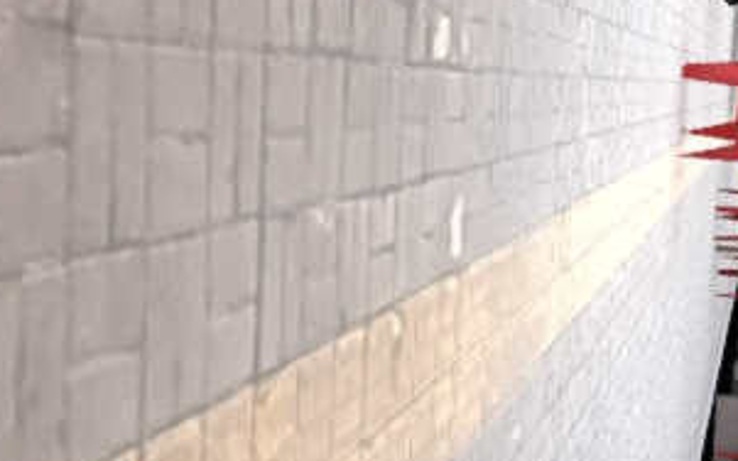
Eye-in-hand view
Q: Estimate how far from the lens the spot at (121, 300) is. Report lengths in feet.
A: 5.8
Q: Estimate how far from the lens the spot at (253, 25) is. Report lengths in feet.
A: 7.0
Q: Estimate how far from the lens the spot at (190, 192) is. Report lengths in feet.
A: 6.4
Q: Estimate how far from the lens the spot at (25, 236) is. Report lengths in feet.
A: 5.0
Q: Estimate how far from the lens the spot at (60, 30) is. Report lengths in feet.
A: 5.2
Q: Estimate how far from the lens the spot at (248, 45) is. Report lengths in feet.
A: 6.9
